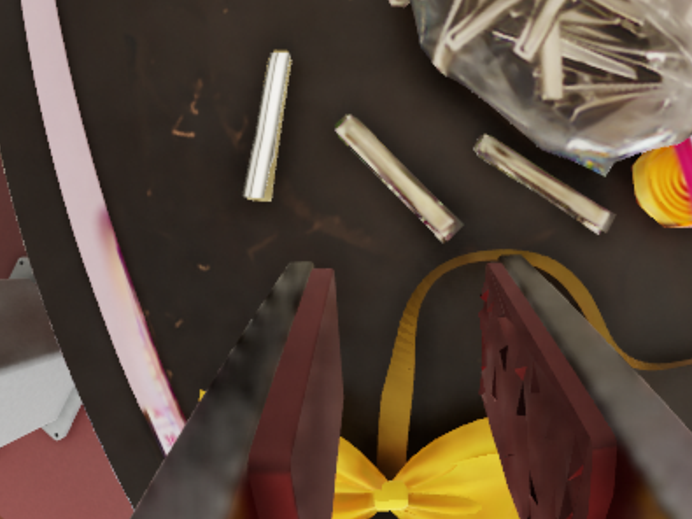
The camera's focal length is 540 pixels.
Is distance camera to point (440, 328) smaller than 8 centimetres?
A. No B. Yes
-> A.
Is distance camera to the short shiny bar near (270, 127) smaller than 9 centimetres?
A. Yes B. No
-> B.
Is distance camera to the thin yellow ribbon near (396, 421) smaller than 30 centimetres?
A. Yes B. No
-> A.
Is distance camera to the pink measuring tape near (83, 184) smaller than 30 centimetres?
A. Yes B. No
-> A.
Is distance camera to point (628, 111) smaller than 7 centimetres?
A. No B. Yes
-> A.
